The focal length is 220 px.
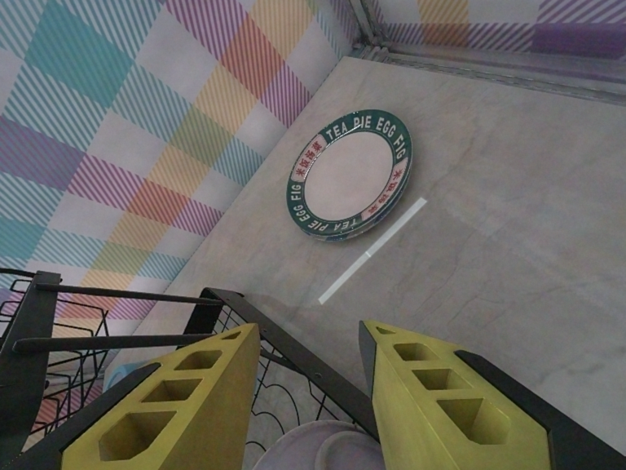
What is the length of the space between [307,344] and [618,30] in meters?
0.477

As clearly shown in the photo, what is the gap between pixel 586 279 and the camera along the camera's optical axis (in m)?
0.166

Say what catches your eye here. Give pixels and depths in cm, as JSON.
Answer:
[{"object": "black dish rack", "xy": [25, 393], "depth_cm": 10.3}, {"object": "white plate", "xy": [353, 165], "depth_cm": 32.2}]

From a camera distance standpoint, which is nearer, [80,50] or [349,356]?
[349,356]

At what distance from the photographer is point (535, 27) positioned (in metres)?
0.263

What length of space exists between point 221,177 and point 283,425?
0.473m

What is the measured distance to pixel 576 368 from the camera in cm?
15.6

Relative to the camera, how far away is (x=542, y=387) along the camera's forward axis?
0.533ft

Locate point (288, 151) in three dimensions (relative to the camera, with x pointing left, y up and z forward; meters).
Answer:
(0.051, 0.177, 0.457)

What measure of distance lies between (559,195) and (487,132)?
0.096 m

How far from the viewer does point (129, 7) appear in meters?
0.300

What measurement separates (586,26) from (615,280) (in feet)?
0.902

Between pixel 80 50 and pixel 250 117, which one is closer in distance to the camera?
pixel 80 50

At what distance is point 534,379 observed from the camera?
16.6cm

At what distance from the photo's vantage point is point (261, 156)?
51.6 centimetres

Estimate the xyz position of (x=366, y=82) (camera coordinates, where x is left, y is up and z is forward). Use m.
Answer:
(-0.094, 0.268, 0.381)

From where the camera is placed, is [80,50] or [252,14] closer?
[80,50]

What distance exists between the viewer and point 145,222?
0.487 m
